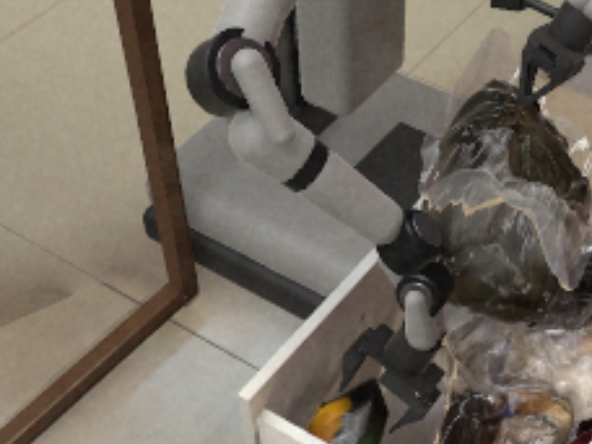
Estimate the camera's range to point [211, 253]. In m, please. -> About 1.82 m
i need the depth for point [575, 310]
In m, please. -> About 1.50 m
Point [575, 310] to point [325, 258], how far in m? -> About 0.38 m
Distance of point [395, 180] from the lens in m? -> About 1.77 m
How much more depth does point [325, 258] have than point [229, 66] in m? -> About 0.48 m
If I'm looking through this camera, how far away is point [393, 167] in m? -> About 1.79 m
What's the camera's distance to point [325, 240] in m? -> About 1.70 m
